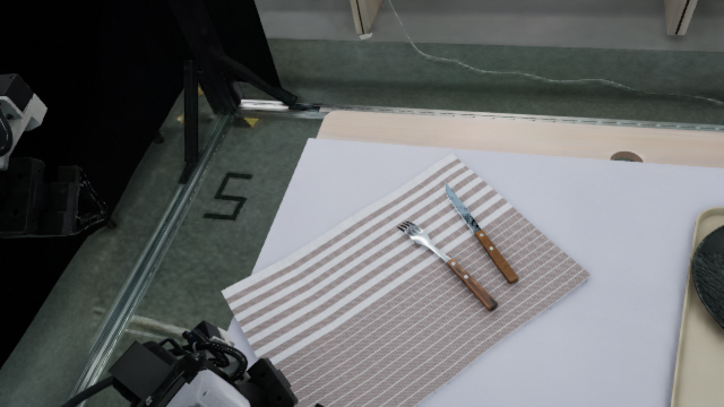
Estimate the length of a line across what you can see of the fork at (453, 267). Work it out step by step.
Physical span ≈ 19.5 cm
Opposite edges: (403, 222), (496, 307)
Span in pixels = √((496 − 403)² + (307 − 222)²) = 126 px
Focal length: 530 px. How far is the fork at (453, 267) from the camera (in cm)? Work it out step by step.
Distance from the camera = focal length × physical span / span in pixels = 530 × 19.5 / 126 = 82.0 cm
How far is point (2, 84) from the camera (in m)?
0.472
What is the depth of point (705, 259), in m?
0.706
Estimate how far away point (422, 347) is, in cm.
71.6
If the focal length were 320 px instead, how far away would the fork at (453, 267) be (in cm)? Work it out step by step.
Distance from the camera = focal length × physical span / span in pixels = 320 × 19.5 / 126 = 49.5 cm
